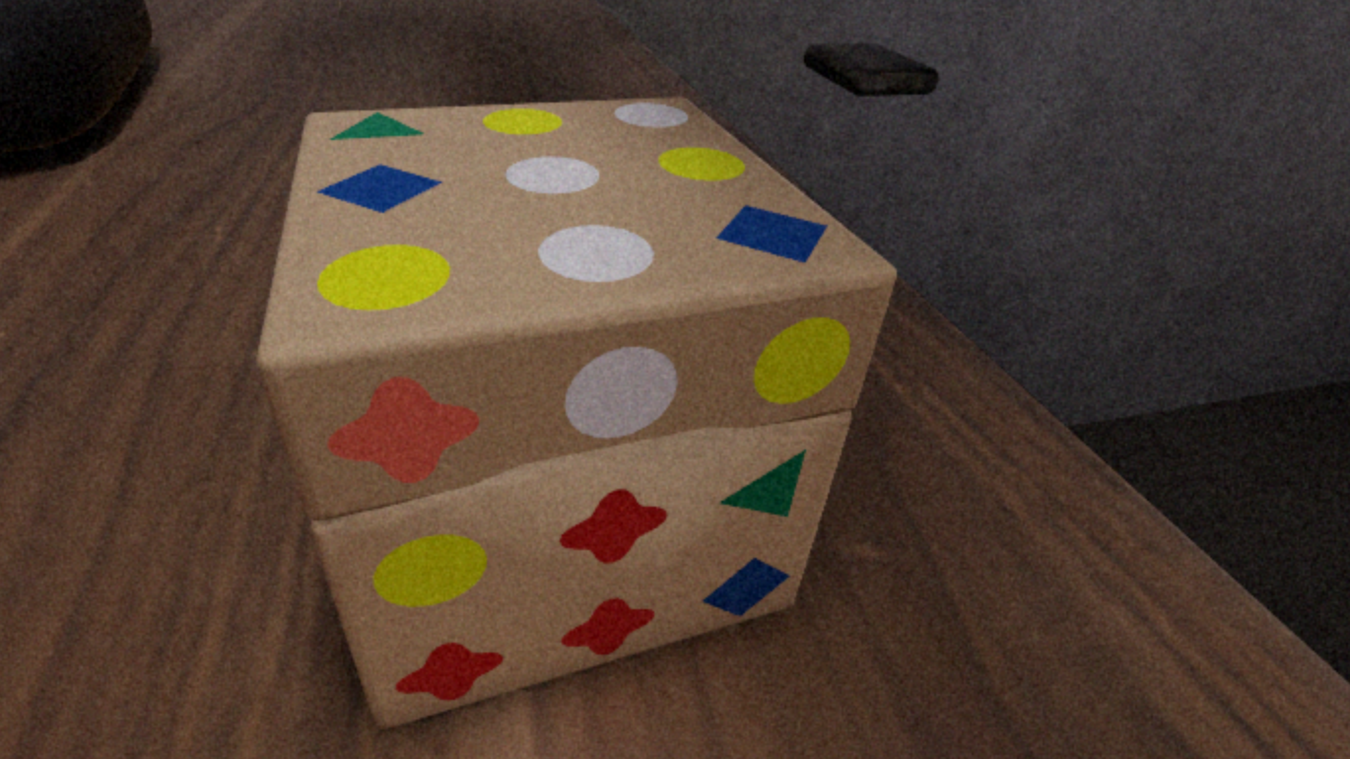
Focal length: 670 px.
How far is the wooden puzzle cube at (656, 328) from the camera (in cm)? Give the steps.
Actual span: about 5.5 cm
Opposite edges: (281, 441), (884, 260)
Span in the image = sqrt((884 - 281)^2 + (441 - 260)^2) = 630 px
Distance from the camera = focal length * actual span / span in the image = 670 * 5.5 / 630 = 5.8 cm
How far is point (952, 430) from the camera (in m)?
0.128
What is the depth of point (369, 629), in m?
0.068
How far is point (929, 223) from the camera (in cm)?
104.3
